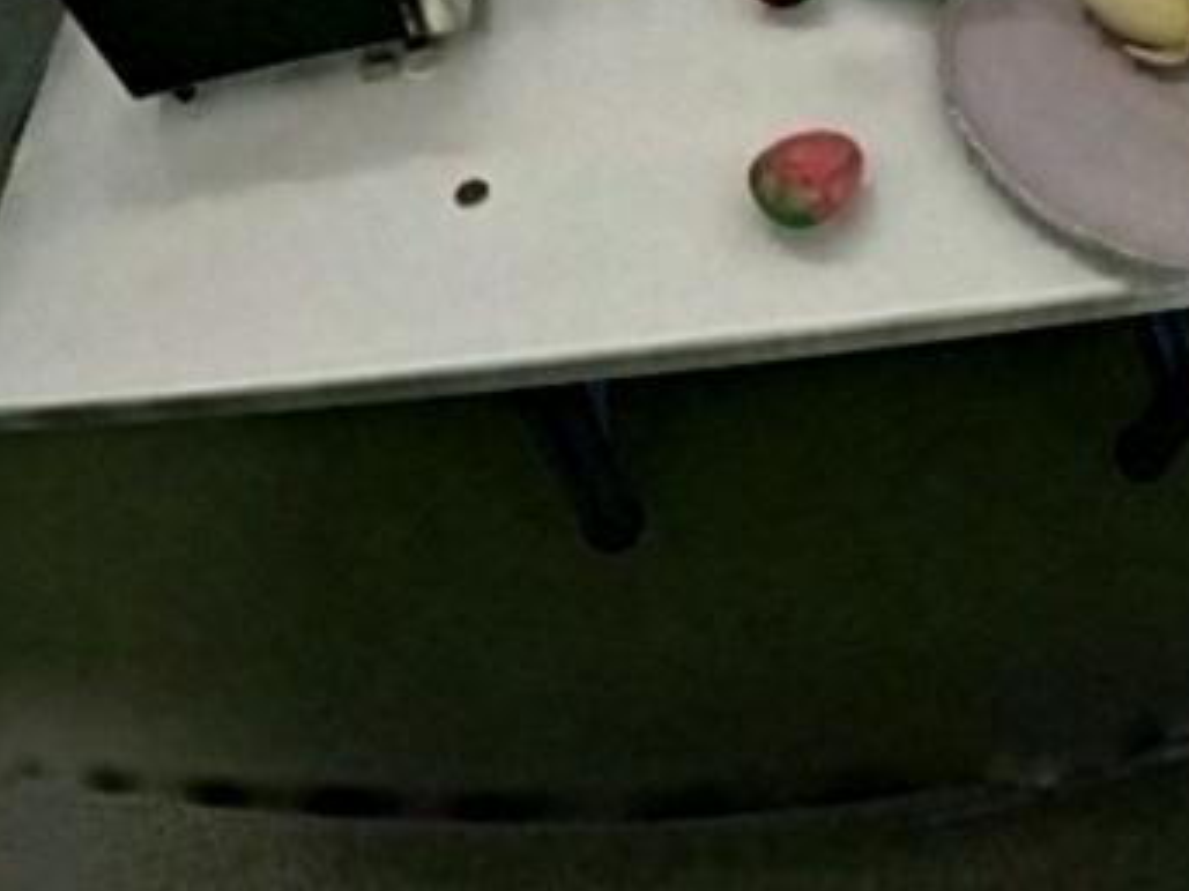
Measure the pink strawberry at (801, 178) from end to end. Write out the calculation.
Physical size ≈ 5.7 cm
Edges: (748, 178), (863, 178)
Size in the image = 863 - 748 = 115 px
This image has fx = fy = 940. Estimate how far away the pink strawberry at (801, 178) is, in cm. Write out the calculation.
Depth = focal length × physical size / size in the image = 940 × 5.7 / 115 = 46.6 cm
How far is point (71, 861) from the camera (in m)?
0.883
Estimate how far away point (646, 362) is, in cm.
45.4
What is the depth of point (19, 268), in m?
0.558
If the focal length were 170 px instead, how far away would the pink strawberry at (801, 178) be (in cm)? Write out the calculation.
Depth = focal length × physical size / size in the image = 170 × 5.7 / 115 = 8.4 cm
